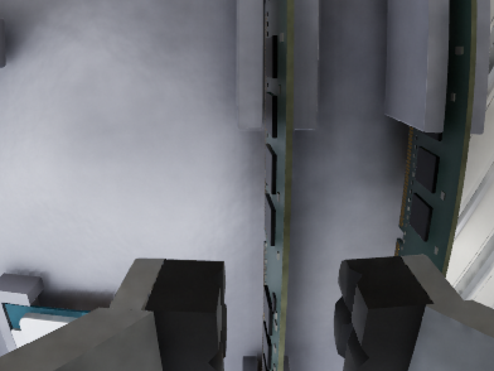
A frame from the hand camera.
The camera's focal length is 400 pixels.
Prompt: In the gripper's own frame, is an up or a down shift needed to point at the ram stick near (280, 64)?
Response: up

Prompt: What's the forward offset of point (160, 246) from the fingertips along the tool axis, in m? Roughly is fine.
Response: 0.04 meters

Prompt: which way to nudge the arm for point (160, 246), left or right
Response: left

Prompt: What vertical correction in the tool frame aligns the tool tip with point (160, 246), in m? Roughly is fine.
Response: down by 0.01 meters

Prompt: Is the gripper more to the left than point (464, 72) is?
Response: yes

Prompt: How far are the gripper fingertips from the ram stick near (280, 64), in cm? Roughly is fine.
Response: 4 centimeters

